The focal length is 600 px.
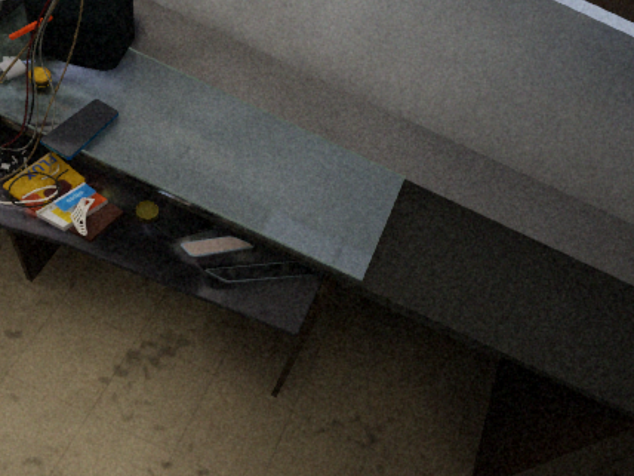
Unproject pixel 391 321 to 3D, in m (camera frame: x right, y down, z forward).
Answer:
(0.265, 0.295, 2.109)

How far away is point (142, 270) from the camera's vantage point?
119.0cm

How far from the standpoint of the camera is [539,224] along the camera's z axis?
1383 mm

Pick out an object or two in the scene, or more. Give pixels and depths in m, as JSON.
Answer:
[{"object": "yellow packet", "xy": [42, 166], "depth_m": 1.257}, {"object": "blue-edged black smartphone", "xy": [95, 117], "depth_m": 1.234}]

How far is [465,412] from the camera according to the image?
1.979m

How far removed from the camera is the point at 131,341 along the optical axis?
1.843 metres

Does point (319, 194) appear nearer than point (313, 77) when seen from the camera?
Yes

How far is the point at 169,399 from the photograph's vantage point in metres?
1.772

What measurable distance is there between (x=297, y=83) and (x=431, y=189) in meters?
0.408

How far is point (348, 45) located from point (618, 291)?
2.677 feet

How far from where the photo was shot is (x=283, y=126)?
4.465 ft

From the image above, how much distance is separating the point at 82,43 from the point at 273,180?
480mm

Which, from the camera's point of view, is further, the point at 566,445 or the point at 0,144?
the point at 566,445

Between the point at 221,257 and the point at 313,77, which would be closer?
the point at 221,257

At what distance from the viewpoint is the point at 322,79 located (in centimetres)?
148.2

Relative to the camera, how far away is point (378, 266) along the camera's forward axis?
122.3 centimetres

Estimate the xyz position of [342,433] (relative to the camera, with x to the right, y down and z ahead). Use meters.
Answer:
(0.081, 0.613, 1.839)

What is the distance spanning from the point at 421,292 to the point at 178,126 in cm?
62.1
